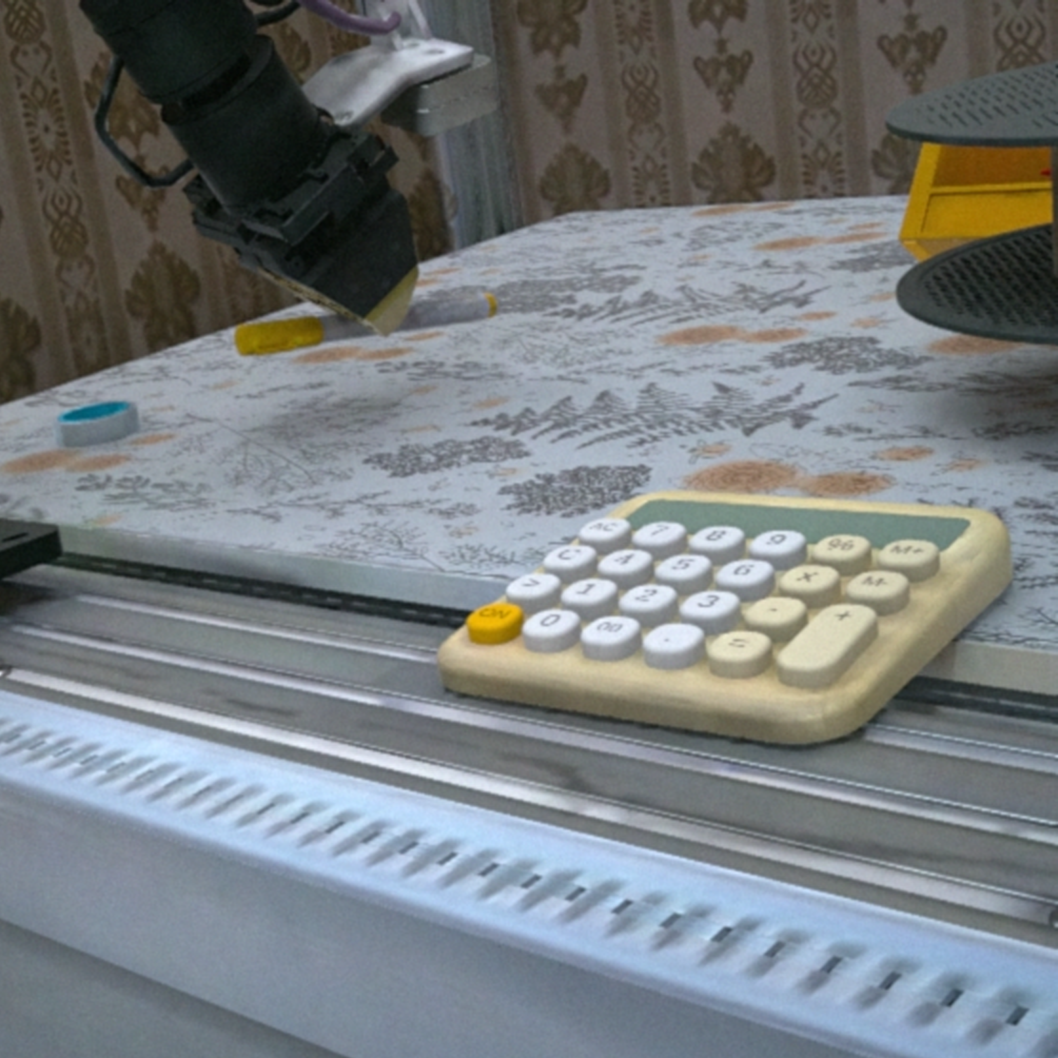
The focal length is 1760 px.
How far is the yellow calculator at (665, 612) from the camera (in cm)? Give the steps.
Real size ≈ 12.4 cm
Edges: (495, 603), (960, 630)
Size in pixels = √((960 - 495)² + (630 - 603)²) = 466 px
Distance from the camera = focal length · real size / size in pixels = 1760 · 12.4 / 466 = 46.8 cm
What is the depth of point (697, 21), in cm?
124.3
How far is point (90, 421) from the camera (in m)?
0.857
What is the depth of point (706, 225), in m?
1.192
